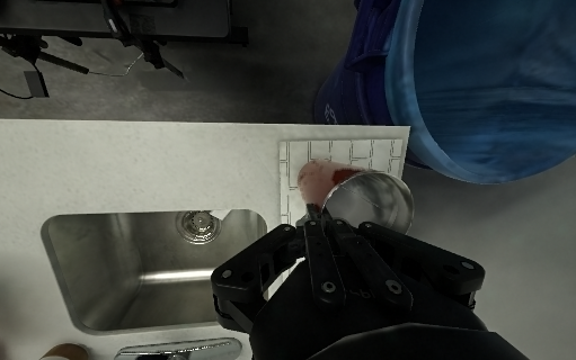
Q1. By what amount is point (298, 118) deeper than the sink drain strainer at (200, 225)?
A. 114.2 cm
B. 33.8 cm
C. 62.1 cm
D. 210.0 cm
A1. C.

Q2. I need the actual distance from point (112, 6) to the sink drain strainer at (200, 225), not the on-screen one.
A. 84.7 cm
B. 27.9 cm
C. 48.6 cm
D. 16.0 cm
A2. C.

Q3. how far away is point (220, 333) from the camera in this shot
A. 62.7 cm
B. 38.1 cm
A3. B.

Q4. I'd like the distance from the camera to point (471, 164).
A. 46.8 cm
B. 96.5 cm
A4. A.

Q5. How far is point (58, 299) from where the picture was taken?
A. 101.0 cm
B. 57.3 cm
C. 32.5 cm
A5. C.

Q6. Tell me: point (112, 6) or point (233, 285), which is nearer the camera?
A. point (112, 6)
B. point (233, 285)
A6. B.

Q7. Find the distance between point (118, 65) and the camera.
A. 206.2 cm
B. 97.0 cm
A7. B.

